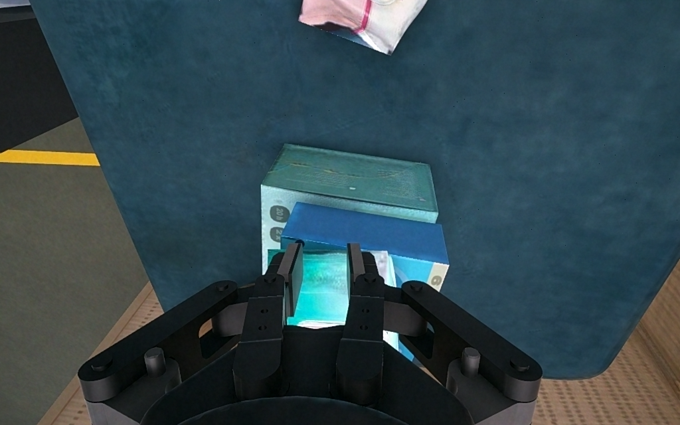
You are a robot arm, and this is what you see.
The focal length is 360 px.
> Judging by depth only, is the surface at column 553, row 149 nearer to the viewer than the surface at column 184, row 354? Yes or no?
no
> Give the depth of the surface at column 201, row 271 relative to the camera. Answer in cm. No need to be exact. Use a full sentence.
From the lens, the surface at column 201, row 271 is about 53 centimeters away.
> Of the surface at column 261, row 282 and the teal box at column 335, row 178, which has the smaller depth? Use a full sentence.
Of the surface at column 261, row 282 and the teal box at column 335, row 178, the shallower in depth is the surface at column 261, row 282.
